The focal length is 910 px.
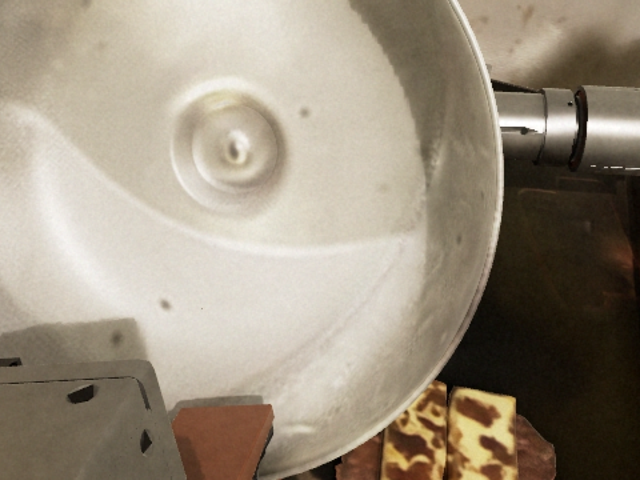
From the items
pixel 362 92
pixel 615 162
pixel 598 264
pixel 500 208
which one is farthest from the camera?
pixel 598 264

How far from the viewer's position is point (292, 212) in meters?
0.270

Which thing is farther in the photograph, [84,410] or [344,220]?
[344,220]

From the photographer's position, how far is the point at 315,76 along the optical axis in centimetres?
26.0

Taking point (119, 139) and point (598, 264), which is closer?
point (119, 139)

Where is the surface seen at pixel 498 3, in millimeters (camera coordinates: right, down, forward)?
(240, -320, 1235)

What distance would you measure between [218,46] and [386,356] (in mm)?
102

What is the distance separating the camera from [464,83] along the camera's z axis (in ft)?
0.756

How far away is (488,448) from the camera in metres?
0.527

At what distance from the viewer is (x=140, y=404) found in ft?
0.484

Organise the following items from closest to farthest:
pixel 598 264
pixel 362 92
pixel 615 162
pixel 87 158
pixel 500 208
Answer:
pixel 500 208 < pixel 362 92 < pixel 87 158 < pixel 615 162 < pixel 598 264

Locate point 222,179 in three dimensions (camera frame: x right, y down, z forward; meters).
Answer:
(-0.030, -0.019, 0.280)

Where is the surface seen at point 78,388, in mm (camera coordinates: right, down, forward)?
(-40, 25, 148)

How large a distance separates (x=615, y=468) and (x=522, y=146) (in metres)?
0.210

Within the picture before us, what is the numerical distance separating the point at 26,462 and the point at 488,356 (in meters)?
0.502

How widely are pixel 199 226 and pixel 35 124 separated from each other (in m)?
0.059

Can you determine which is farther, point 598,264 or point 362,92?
point 598,264

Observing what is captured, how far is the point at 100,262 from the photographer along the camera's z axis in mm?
284

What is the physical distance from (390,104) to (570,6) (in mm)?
1045

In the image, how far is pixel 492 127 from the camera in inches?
7.98

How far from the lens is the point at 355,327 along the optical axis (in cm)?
26.6

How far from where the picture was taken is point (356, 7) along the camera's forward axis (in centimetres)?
25.1

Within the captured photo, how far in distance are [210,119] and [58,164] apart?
0.050 meters
